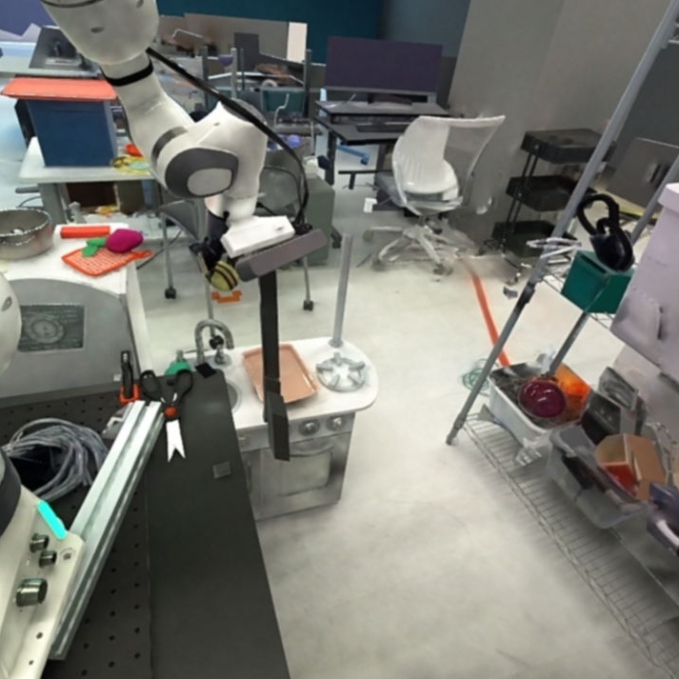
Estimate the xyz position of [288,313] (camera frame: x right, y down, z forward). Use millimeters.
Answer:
(-251, -126, 2252)

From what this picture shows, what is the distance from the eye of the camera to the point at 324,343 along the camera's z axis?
1.371 m

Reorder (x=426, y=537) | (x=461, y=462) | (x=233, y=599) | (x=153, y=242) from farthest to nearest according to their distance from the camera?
(x=153, y=242) > (x=461, y=462) > (x=426, y=537) > (x=233, y=599)

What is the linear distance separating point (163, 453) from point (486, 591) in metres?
1.034

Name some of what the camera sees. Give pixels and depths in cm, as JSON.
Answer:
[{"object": "black scissors", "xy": [169, 414], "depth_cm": 74.5}, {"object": "white chair", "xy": [450, 155], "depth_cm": 230.4}, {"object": "grey cable coil", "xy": [29, 463], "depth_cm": 62.6}, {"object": "yellow plush", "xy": [226, 281], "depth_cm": 91.8}, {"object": "red block", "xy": [73, 233], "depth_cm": 93.3}, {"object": "toy oven door", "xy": [285, 482], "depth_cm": 128.9}]

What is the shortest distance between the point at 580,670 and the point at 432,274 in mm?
1924

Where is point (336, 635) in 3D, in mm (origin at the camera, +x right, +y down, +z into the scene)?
(-7, 737, 1157)

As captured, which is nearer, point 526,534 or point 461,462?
point 526,534

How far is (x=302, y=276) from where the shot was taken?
2552mm

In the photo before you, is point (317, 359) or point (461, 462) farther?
point (461, 462)

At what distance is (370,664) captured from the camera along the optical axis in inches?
43.94

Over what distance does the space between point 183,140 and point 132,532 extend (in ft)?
1.743

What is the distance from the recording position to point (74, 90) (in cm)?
185.4

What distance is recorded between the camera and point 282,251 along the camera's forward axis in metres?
0.670

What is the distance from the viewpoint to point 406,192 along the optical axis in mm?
2475

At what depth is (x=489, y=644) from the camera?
3.874 feet

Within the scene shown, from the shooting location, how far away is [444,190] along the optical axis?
96.04 inches

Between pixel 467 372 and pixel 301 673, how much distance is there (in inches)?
51.87
